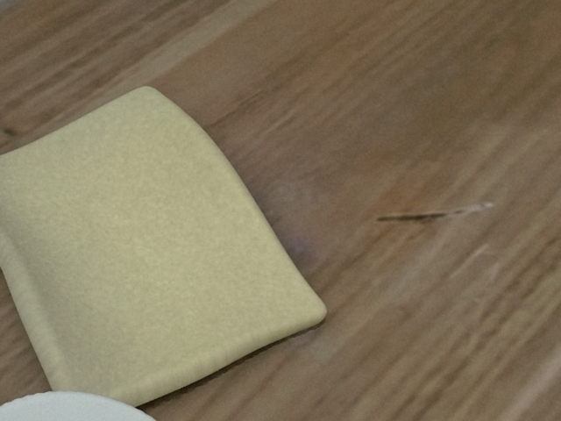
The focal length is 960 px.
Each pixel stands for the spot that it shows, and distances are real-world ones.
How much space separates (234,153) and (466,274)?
87mm

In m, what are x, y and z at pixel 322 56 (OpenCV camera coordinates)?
(0.015, -0.057, 0.357)

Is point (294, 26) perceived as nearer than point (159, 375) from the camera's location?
No

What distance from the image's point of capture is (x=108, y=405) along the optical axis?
10.6 centimetres

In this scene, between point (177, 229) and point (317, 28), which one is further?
point (317, 28)

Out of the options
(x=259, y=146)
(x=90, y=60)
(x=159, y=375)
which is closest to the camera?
(x=159, y=375)

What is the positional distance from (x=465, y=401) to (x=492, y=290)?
1.56 inches

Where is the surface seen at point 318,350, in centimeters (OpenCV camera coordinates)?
(1.1, 4.0, 27.4)

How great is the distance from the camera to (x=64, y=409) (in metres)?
0.103

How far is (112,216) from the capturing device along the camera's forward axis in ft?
0.963

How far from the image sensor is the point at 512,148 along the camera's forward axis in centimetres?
32.8

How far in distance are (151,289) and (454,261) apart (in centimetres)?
9.3

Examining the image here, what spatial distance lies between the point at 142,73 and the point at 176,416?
140 millimetres

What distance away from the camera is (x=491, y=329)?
280 mm

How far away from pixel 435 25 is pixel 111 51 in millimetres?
123

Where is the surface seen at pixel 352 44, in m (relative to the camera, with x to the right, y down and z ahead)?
(0.027, -0.062, 0.362)

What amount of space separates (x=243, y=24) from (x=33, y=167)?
4.27 inches

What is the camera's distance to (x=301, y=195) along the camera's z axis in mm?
312

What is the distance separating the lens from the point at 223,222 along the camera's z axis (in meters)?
0.283

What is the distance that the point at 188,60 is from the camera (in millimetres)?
354

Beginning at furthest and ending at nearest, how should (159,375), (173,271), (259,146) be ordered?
(259,146)
(173,271)
(159,375)

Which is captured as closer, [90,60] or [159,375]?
[159,375]

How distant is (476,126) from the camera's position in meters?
0.334
